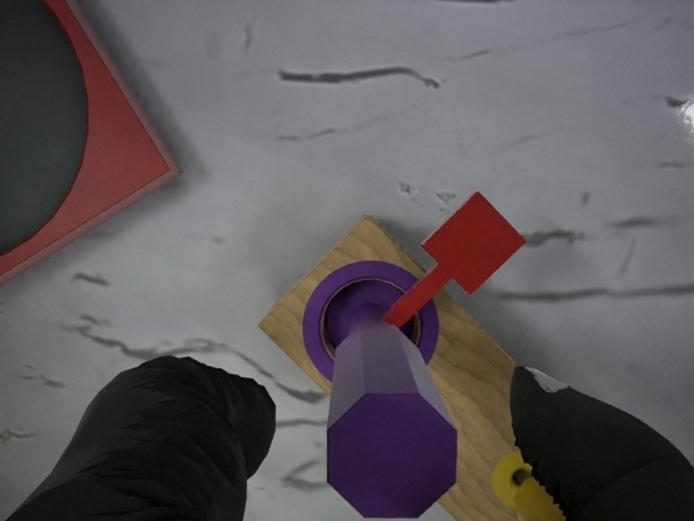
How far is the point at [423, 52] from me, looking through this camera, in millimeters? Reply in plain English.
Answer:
It's 221 mm away.
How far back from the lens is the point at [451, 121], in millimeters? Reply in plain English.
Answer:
Roughly 224 mm.
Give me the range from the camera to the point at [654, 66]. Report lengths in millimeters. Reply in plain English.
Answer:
I'd say 221 mm.
